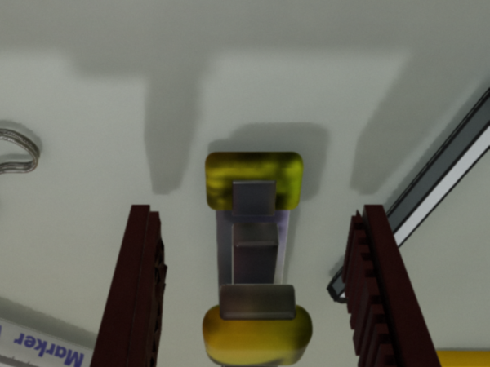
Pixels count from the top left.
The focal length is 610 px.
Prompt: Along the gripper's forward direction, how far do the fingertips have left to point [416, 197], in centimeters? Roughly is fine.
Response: About 1cm.

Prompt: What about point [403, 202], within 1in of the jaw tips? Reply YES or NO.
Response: NO

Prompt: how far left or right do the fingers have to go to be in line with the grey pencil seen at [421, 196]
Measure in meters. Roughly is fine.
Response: Roughly 0.04m right for the grey pencil seen at [421, 196].

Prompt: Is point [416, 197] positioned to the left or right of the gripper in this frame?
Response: Confirmed: right.

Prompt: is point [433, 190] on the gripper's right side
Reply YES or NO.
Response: YES

